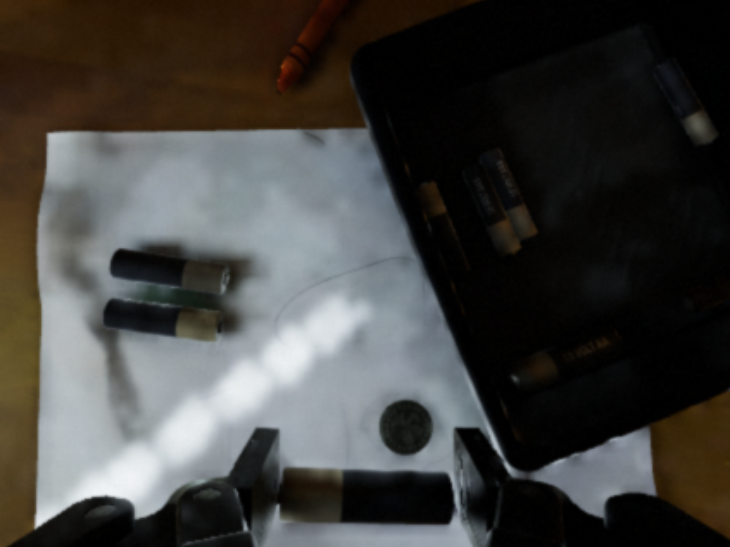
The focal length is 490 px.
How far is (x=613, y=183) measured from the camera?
23.0 centimetres

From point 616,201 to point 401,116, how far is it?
0.110 metres

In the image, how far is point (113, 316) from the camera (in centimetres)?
21.1

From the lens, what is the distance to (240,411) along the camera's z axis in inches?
8.97

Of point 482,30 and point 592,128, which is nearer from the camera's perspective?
point 482,30

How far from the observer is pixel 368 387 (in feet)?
0.753

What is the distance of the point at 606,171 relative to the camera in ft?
0.755

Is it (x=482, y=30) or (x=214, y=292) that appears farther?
(x=214, y=292)

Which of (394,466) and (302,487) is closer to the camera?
(302,487)

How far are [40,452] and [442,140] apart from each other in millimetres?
230

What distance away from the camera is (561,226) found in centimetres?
22.9

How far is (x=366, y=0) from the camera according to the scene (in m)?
0.232

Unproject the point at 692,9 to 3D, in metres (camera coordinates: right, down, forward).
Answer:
(0.149, -0.121, 0.212)

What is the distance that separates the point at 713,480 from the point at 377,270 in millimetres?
189

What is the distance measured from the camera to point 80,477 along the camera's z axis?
222 millimetres

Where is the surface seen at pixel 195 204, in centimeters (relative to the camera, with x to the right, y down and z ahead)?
(-7.8, -3.3, 22.2)

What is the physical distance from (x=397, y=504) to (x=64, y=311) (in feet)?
0.563
